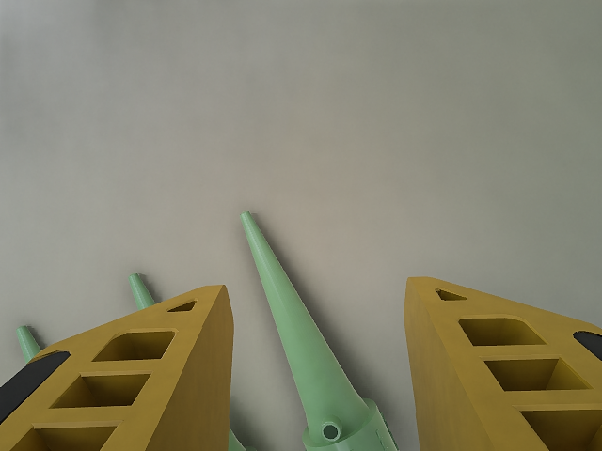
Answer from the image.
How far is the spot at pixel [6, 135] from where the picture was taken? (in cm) 16.7 cm.
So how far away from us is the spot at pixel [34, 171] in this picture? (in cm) 16.8 cm.
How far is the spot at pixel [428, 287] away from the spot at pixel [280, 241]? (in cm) 8.3 cm.
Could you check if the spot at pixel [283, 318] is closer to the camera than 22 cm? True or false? True.
